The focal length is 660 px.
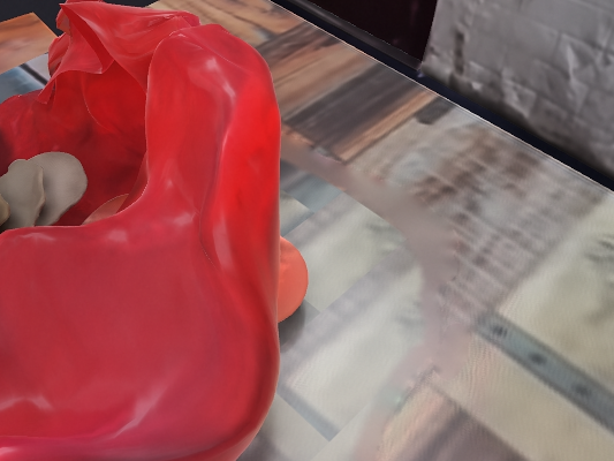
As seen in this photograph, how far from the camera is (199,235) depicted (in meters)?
0.274

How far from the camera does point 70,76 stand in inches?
17.61

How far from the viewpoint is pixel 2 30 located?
1031 mm

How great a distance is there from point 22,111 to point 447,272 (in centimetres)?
30.8

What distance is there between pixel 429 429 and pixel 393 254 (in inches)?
4.25

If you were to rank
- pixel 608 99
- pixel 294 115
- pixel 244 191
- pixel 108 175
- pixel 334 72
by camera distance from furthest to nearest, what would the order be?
pixel 608 99 → pixel 334 72 → pixel 294 115 → pixel 108 175 → pixel 244 191

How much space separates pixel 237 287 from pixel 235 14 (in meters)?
0.344

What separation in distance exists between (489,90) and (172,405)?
144.6 cm

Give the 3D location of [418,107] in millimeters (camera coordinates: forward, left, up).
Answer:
(479, -81, 88)

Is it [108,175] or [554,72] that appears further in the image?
[554,72]

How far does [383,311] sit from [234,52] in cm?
15.6

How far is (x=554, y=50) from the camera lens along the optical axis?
1388 millimetres

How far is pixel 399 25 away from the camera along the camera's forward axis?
1689 mm

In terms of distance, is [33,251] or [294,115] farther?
[294,115]

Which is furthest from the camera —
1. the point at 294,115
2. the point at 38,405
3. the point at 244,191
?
the point at 294,115

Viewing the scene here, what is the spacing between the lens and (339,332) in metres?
0.352

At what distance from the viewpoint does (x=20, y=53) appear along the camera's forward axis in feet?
3.257

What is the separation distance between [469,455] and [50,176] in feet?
0.955

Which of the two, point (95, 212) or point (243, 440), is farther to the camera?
point (95, 212)

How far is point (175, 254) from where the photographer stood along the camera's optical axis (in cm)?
26.9

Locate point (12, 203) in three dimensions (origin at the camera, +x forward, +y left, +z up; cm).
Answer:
(38.8, 17.2, 1.6)

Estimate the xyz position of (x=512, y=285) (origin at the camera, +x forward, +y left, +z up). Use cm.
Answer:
(37.6, -11.6, -3.1)

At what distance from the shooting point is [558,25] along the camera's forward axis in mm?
1353
